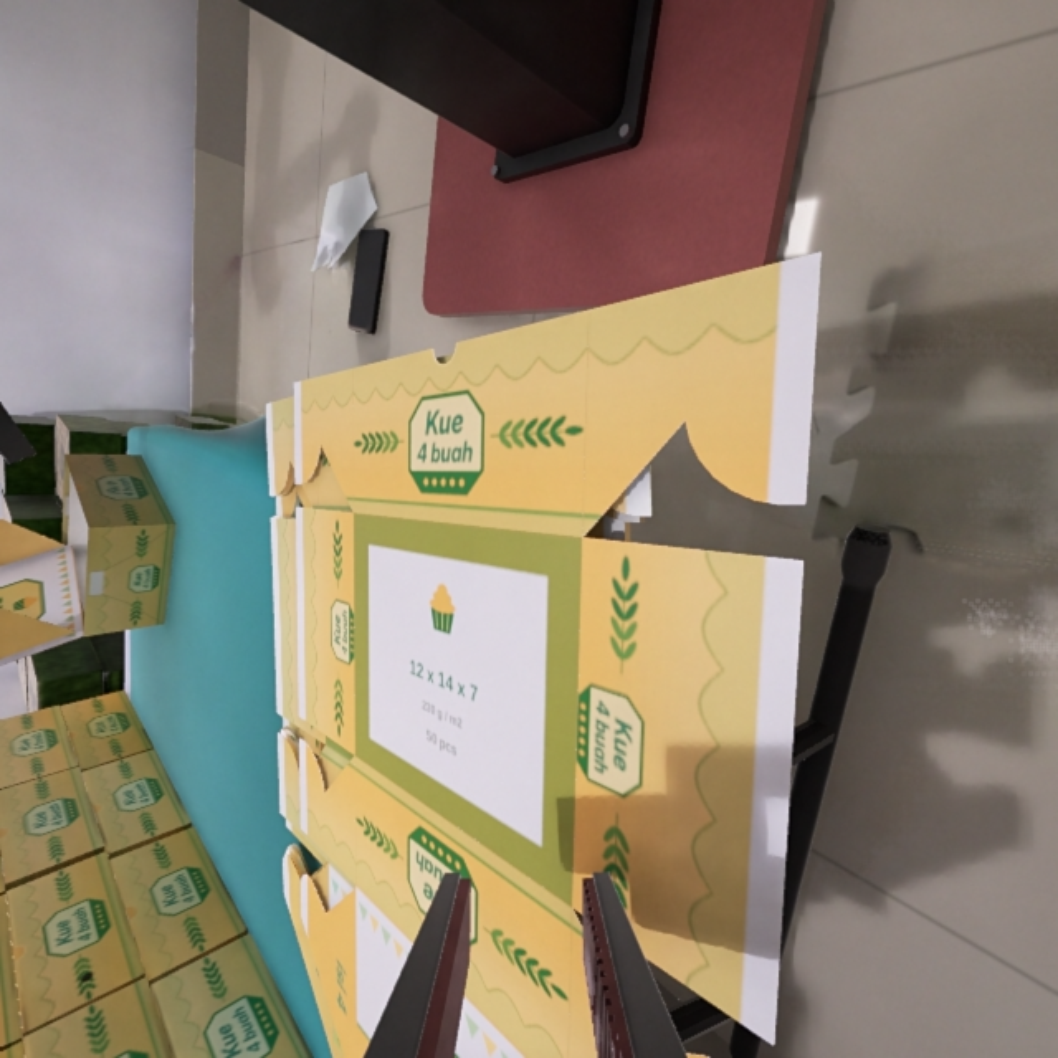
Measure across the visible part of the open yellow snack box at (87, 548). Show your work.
Real size ≈ 18.5 cm
Edge pixels: (87, 455), (87, 636)
Size in the image = 636 - 455 = 181 px
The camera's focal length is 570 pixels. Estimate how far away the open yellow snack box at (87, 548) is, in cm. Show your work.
Distance = focal length · real size / size in the image = 570 · 18.5 / 181 = 58.3 cm
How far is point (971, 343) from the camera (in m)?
0.390
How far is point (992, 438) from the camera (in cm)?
38.4
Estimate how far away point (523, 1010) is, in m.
0.204
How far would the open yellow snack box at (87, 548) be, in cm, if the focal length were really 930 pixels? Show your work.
Distance = focal length · real size / size in the image = 930 · 18.5 / 181 = 95.1 cm
